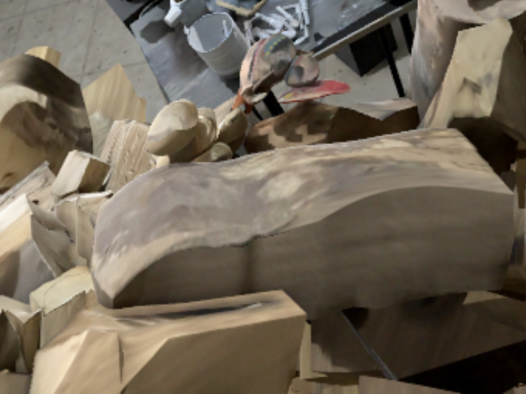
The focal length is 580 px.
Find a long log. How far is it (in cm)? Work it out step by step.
Position in the image: (146, 240)
Endpoints: (91, 262), (513, 204)
Span in the image = sqrt((513 - 91)^2 + (262 - 204)^2) = 426 px
Real span: about 46.4 cm
Depth = focal length * real span / span in the image = 580 * 46.4 / 426 = 63.2 cm
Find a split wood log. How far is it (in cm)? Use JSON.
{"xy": [44, 121], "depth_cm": 132.2}
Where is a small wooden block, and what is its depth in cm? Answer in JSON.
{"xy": [85, 166], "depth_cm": 106.8}
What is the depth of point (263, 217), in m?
0.644
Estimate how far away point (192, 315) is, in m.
0.616
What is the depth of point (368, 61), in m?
1.745
